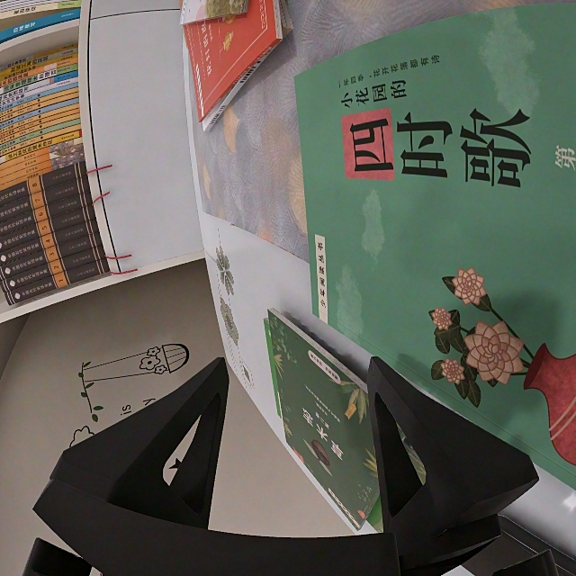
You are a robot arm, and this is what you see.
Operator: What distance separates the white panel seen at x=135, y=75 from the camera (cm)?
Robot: 35.0 centimetres
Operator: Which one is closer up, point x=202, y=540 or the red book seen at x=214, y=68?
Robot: Point x=202, y=540
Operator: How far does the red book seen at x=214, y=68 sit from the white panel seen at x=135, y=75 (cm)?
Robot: 26.9 centimetres
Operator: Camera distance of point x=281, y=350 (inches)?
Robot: 10.8 inches
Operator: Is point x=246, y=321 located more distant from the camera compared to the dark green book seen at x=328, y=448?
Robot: Yes
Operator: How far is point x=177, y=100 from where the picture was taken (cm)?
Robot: 41.1 centimetres
